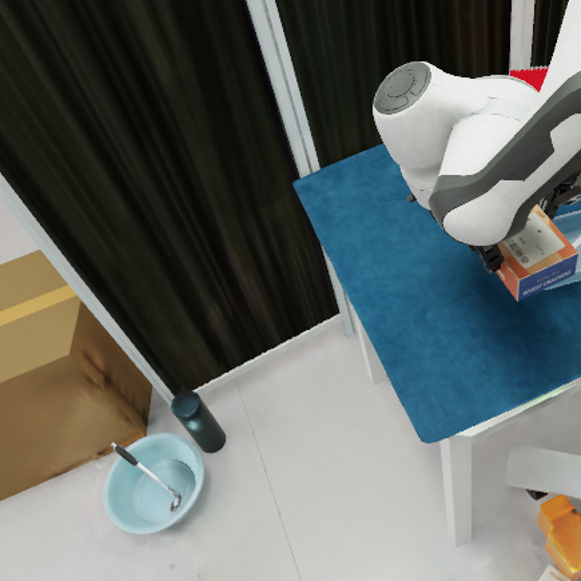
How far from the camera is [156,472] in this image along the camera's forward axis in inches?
70.21

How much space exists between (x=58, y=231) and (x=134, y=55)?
0.359m

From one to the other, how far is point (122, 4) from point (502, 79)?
0.629 meters

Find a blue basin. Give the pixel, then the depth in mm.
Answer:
(178, 464), 1785 mm

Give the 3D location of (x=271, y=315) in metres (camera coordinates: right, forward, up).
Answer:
(-0.044, 1.698, -0.064)

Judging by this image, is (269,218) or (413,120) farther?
(269,218)

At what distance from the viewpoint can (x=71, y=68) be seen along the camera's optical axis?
41.89 inches

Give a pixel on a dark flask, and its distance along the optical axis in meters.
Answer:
(205, 434), 1.700 meters

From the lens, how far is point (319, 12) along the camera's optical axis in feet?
3.842

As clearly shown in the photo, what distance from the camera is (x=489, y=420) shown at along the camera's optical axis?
0.905 meters

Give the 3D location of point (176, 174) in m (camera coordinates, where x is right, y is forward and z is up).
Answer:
(-0.210, 1.279, 0.218)

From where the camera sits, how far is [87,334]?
1613 mm

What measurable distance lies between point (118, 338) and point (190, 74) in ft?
2.034

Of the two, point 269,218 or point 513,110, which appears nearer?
point 513,110

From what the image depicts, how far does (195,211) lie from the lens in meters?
1.359

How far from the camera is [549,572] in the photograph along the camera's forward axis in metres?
1.383

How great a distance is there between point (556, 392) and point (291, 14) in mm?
763

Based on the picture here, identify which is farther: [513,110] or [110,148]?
[110,148]

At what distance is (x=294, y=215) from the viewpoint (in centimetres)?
148.7
